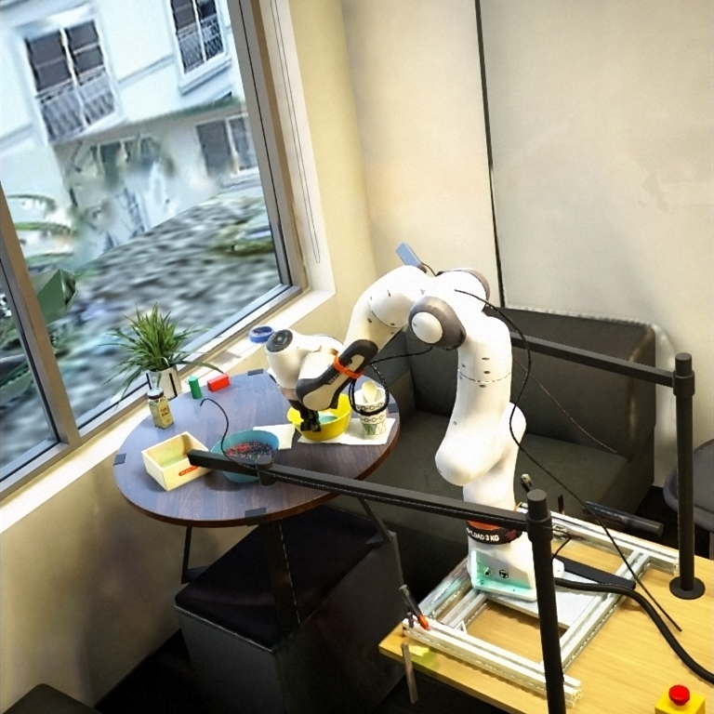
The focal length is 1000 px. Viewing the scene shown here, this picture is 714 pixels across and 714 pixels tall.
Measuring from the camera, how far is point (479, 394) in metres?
2.038

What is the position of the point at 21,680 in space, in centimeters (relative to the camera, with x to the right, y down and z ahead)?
(-99.8, 96.2, 297.1)

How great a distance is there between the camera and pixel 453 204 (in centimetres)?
385.6

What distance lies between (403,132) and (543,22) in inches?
28.66

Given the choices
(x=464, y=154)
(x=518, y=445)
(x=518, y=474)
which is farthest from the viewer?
(x=464, y=154)

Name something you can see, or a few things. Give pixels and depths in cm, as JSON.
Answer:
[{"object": "potted green plant", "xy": [159, 349], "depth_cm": 326.9}, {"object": "white paper towel", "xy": [355, 437], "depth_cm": 257.2}, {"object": "seasoning jar", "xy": [165, 421], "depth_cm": 277.8}]

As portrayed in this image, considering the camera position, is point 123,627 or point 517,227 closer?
point 123,627

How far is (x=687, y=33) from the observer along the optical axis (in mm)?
3070

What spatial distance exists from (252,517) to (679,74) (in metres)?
1.957

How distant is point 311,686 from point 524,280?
70.25 inches

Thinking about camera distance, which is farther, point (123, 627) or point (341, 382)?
point (123, 627)

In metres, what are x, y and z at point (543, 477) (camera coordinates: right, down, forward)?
(0.646, 0.417, 3.457)

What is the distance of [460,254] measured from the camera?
3945 mm

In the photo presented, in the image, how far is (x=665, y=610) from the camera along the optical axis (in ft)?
7.065

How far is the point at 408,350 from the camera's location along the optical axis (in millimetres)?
3882

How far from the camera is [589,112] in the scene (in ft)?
11.037

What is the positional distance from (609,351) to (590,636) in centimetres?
150.3

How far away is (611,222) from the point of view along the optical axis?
350.5cm
